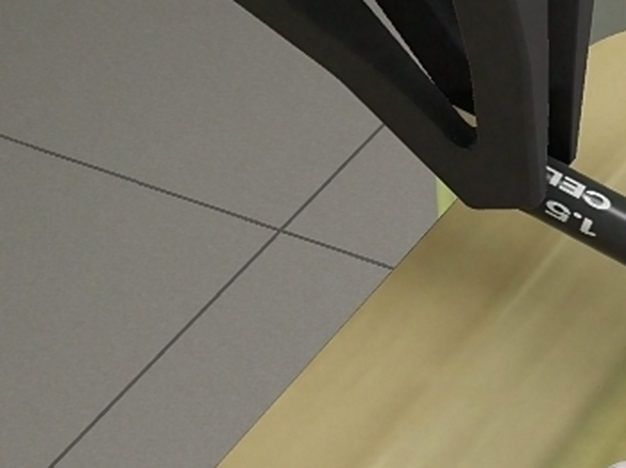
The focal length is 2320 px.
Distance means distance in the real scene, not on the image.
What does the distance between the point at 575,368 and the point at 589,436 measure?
3.4cm

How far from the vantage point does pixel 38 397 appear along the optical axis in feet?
6.28

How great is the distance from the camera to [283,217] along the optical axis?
6.804ft

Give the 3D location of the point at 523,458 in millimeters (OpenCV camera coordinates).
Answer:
(70, 74, 765)

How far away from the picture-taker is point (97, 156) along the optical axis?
2168 millimetres

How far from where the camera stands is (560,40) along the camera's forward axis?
0.38m

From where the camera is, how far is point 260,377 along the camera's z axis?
6.268 feet

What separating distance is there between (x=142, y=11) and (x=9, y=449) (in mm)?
627

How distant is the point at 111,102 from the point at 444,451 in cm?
149.4

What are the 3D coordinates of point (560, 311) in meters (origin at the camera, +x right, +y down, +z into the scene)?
(0.088, 0.028, 0.821)

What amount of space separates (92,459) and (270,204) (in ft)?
1.13

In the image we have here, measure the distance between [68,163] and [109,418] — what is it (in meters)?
0.35

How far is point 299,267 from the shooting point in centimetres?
201.7

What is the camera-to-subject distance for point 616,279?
832 mm

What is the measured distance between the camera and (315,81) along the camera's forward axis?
7.325 ft

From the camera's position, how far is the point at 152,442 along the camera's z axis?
186.2 cm

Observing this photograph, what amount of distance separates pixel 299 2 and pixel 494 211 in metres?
0.51

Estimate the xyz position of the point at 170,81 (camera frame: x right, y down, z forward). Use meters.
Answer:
(-0.136, -0.147, 2.252)
